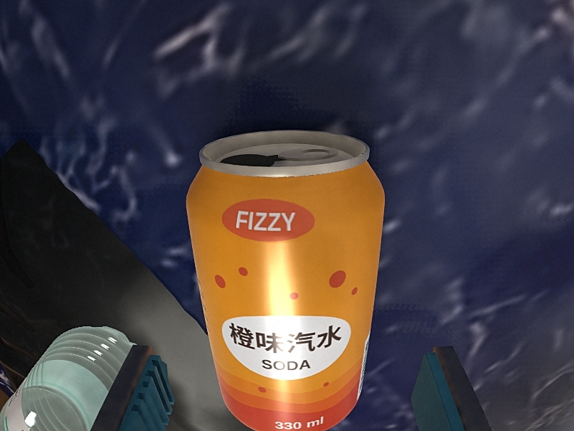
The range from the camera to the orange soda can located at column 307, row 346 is eleven centimetres.
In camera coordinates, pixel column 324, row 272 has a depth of ten centimetres.
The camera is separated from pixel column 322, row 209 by nine centimetres.
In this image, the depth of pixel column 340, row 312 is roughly eleven centimetres.
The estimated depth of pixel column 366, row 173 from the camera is eleven centimetres.
